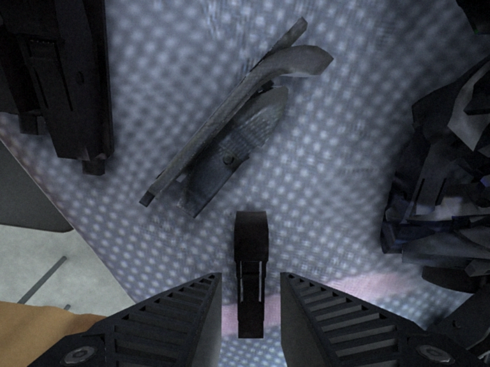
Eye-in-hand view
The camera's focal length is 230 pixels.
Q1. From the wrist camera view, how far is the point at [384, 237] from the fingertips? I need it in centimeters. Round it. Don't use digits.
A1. six centimetres

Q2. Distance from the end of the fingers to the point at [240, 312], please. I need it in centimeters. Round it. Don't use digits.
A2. one centimetre

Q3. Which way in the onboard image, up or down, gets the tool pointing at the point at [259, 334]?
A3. down

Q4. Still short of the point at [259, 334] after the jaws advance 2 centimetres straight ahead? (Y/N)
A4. N

